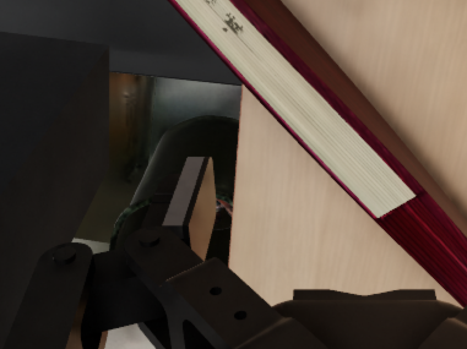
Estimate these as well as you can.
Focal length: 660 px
In the plane at right angles to the fingers, the tool must move to align with the dark red folding fan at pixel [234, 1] by 5 centimeters left and 2 centimeters up.
Distance from the fingertips to the spot at pixel [408, 65]: 14 centimeters.
For the fingertips to be even with the dark red folding fan, the arm must advance 11 centimeters.
